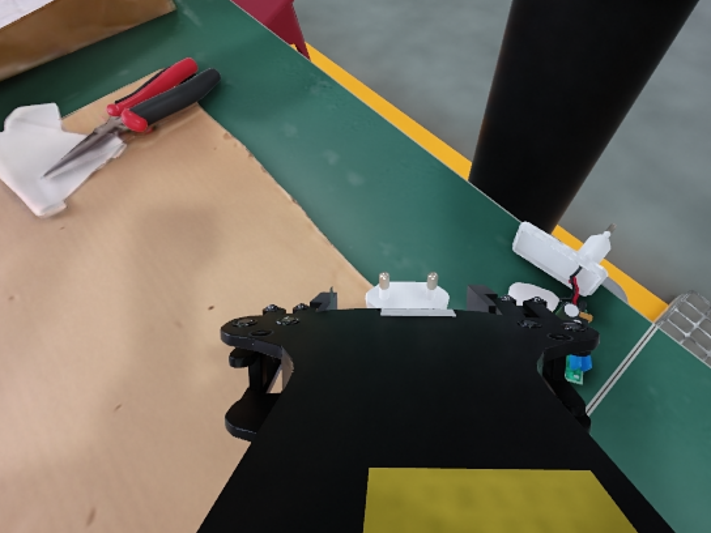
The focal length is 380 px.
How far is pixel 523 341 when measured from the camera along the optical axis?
0.08 m

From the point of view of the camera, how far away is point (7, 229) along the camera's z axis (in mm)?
300

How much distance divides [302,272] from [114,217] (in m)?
0.15

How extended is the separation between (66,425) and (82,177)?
0.19m

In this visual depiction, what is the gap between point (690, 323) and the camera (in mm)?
897

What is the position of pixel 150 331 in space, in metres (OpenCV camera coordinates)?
(-0.123, 0.040, 0.249)

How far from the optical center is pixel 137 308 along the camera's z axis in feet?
0.84

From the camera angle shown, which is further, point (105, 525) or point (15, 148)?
point (15, 148)

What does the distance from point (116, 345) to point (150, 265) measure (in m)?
0.06

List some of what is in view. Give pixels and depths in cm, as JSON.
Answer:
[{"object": "white cloth", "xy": [26, 150], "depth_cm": 33.7}, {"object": "opened white charger", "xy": [529, 247], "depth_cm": 24.3}]

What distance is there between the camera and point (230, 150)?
323 mm

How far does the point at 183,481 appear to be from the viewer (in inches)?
8.05

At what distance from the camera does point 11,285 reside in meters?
0.28

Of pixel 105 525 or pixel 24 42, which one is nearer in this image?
pixel 105 525

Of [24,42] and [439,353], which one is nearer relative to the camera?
[439,353]

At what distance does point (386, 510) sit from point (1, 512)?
0.27 metres

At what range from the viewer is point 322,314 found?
4.06 inches

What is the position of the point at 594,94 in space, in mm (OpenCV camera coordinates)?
(190, -135, 282)
